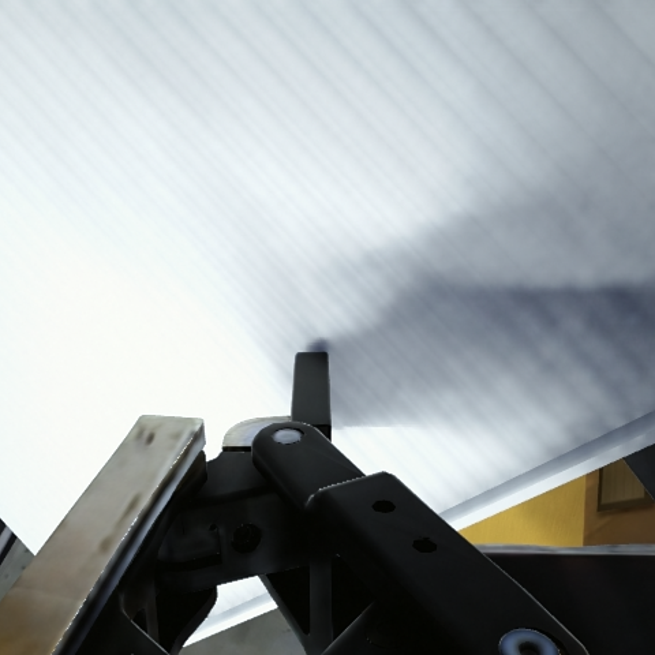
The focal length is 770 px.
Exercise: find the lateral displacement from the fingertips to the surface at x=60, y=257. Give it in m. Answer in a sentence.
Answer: The left/right displacement of the surface at x=60, y=257 relative to the tool tip is 0.099 m to the left.
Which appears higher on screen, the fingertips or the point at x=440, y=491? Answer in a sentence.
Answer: In the image, the fingertips appear higher than the point at x=440, y=491.
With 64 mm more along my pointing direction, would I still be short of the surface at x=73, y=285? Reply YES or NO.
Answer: NO
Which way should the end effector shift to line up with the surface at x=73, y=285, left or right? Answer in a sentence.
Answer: To reach the surface at x=73, y=285, the hand has to go left.
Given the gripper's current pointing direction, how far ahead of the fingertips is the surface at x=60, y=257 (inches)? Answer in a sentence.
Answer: The approach-axis offset between the TCP and the surface at x=60, y=257 is 1.2 in.
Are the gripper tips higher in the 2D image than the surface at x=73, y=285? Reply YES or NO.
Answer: NO.
